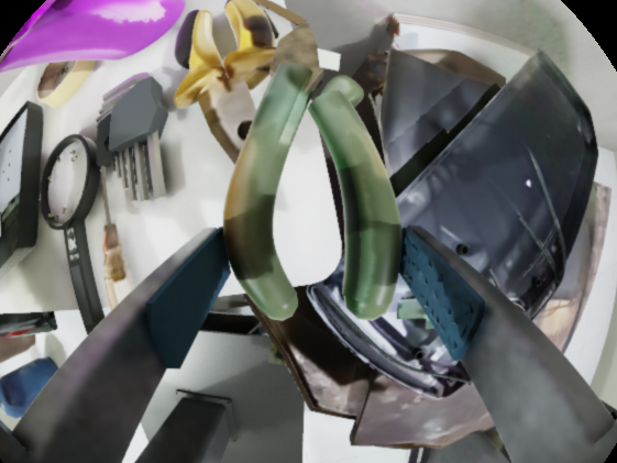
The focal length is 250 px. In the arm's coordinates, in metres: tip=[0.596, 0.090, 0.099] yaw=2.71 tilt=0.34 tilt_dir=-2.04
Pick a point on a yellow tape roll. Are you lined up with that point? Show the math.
Yellow tape roll: at (73, 91)
Going straight down, the gripper lands at: (310, 244)
Error right in the picture ≈ -0.237 m
Error up in the picture ≈ 0.166 m
Picture right, in the arm's axes = (cos(yaw), sin(yaw)) = (cos(2.71), sin(2.71)) = (-0.908, 0.418)
Picture up, in the arm's axes = (-sin(yaw), cos(yaw)) = (-0.418, -0.908)
Move = error right × picture right + error up × picture up = -0.237 × (-0.908, 0.418) + 0.166 × (-0.418, -0.908) = (0.146, -0.250) m
Target = tip + move = (0.596, 0.090) + (0.146, -0.250) = (0.742, -0.160) m
Length of the move = √(0.146² + (-0.250)²) = 0.290 m
Lined up (within 0.02 m)? 0.290 ≥ 0.02, so no
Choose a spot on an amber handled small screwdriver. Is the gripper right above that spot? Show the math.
Amber handled small screwdriver: at (123, 282)
Going straight down, the gripper lands at: (310, 244)
Error right in the picture ≈ -0.127 m
Error up in the picture ≈ -0.021 m
Picture right, in the arm's axes = (cos(yaw), sin(yaw)) = (cos(2.71), sin(2.71)) = (-0.908, 0.418)
Picture up, in the arm's axes = (-sin(yaw), cos(yaw)) = (-0.418, -0.908)
Move = error right × picture right + error up × picture up = -0.127 × (-0.908, 0.418) + (-0.021) × (-0.418, -0.908) = (0.124, -0.034) m
Target = tip + move = (0.596, 0.090) + (0.124, -0.034) = (0.720, 0.056) m
Length of the move = √(0.124² + (-0.034)²) = 0.129 m
Lined up (within 0.02 m)? 0.129 ≥ 0.02, so no
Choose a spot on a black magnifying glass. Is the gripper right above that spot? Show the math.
Black magnifying glass: at (66, 188)
Going straight down, the gripper lands at: (310, 244)
Error right in the picture ≈ -0.209 m
Error up in the picture ≈ 0.055 m
Picture right, in the arm's axes = (cos(yaw), sin(yaw)) = (cos(2.71), sin(2.71)) = (-0.908, 0.418)
Picture up, in the arm's axes = (-sin(yaw), cos(yaw)) = (-0.418, -0.908)
Move = error right × picture right + error up × picture up = -0.209 × (-0.908, 0.418) + 0.055 × (-0.418, -0.908) = (0.167, -0.137) m
Target = tip + move = (0.596, 0.090) + (0.167, -0.137) = (0.763, -0.047) m
Length of the move = √(0.167² + (-0.137)²) = 0.216 m
Lined up (within 0.02 m)? 0.216 ≥ 0.02, so no
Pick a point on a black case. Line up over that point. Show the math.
Black case: at (24, 220)
Going straight down, the gripper lands at: (310, 244)
Error right in the picture ≈ -0.277 m
Error up in the picture ≈ 0.034 m
Picture right, in the arm's axes = (cos(yaw), sin(yaw)) = (cos(2.71), sin(2.71)) = (-0.908, 0.418)
Picture up, in the arm's axes = (-sin(yaw), cos(yaw)) = (-0.418, -0.908)
Move = error right × picture right + error up × picture up = -0.277 × (-0.908, 0.418) + 0.034 × (-0.418, -0.908) = (0.237, -0.147) m
Target = tip + move = (0.596, 0.090) + (0.237, -0.147) = (0.833, -0.057) m
Length of the move = √(0.237² + (-0.147)²) = 0.279 m
Already lined up (within 0.02 m)? 0.279 ≥ 0.02, so no
